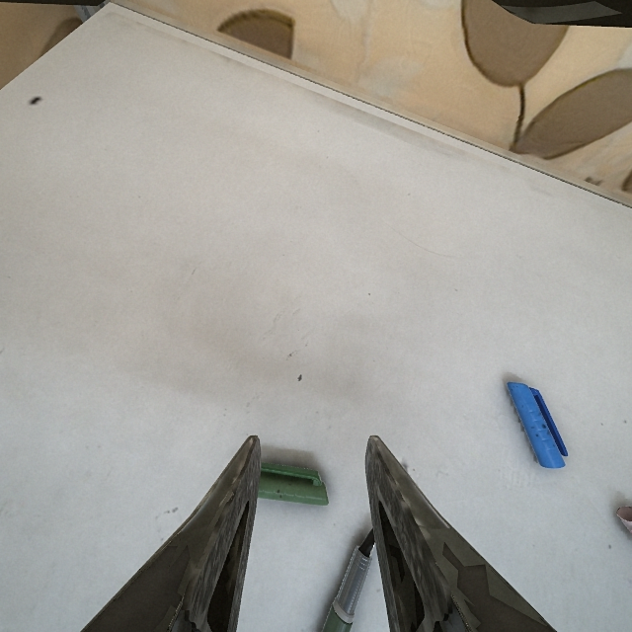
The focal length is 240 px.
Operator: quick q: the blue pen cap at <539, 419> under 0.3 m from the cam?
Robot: Yes
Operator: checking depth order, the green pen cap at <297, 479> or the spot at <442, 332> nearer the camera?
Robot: The green pen cap at <297, 479>
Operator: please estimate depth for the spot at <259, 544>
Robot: Roughly 13.9 cm
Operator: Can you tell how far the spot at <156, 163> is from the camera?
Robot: Roughly 20.7 cm
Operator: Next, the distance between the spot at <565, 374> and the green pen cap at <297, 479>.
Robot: Roughly 21.9 cm
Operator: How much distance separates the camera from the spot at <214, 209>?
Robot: Roughly 20.0 cm
